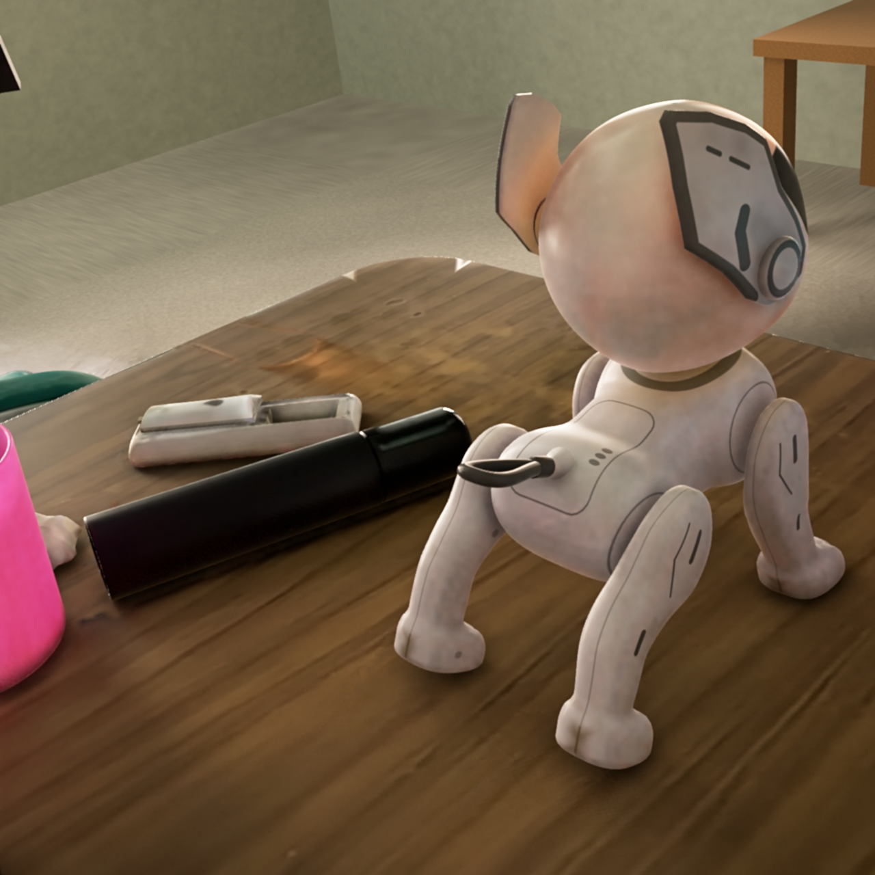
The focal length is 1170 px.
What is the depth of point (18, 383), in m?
0.747
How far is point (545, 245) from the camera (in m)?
0.414
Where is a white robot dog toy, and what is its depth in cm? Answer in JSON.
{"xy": [681, 225], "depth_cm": 35.8}
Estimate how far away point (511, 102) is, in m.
0.388
